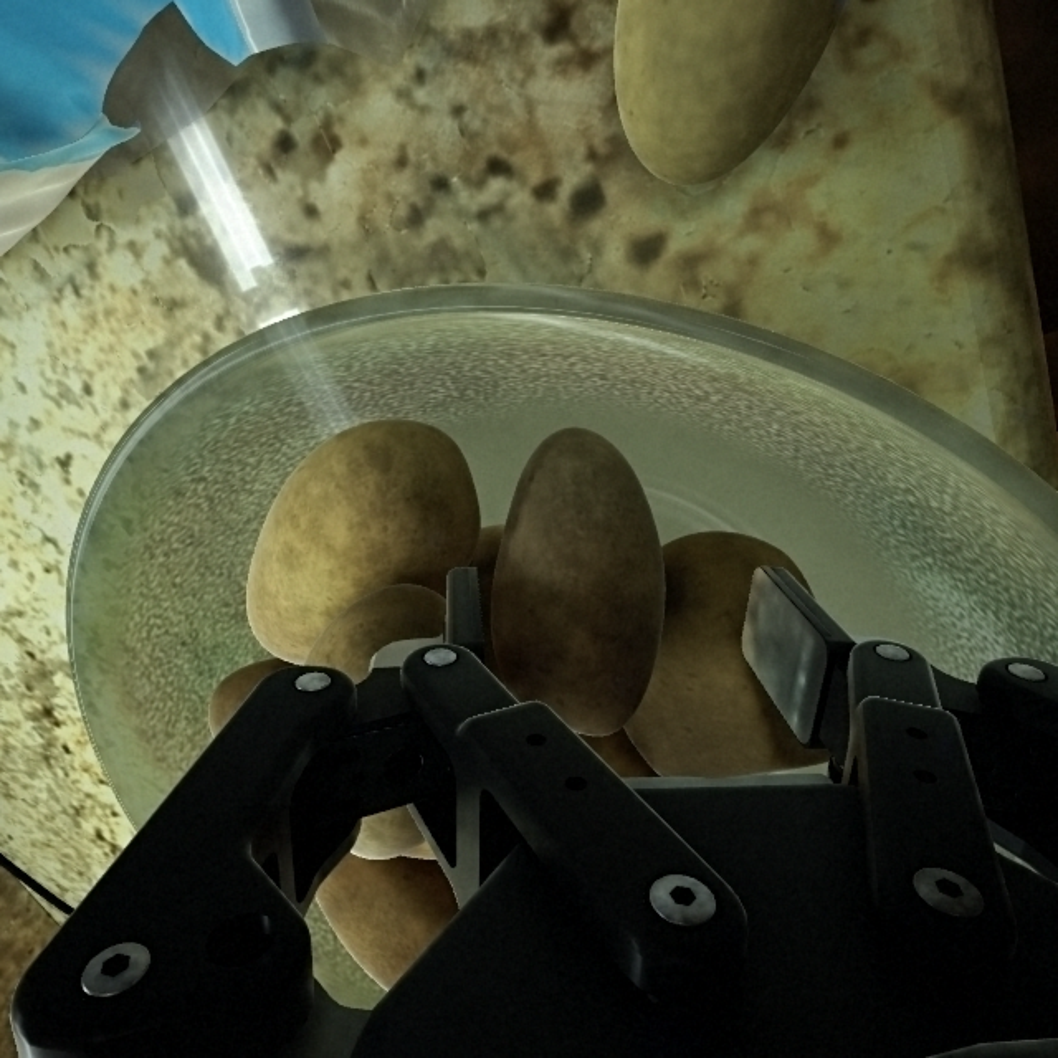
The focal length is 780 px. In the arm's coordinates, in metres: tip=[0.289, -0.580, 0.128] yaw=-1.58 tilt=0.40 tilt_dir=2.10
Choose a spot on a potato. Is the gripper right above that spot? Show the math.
Potato: at (552, 617)
Going straight down, the gripper lands at: (638, 515)
Gap right in the picture ≈ -0.015 m
Gap up in the picture ≈ -0.020 m
Picture right, in the arm's axes = (cos(yaw), sin(yaw)) = (cos(-1.58), sin(-1.58)) = (-0.009, -1.000)
Picture up, in the arm's axes = (-sin(yaw), cos(yaw)) = (1.000, -0.009)
Move = gap right × picture right + gap up × picture up = -0.015 × (-0.009, -1.000) + (-0.020) × (1.000, -0.009) = (-0.020, 0.015) m
Goal = tip + move = (0.289, -0.580) + (-0.020, 0.015) = (0.269, -0.565) m
Length of the move = √((-0.020)² + 0.015²) = 0.025 m
Lined up (within 0.02 m)? 0.025 ≥ 0.02, so no
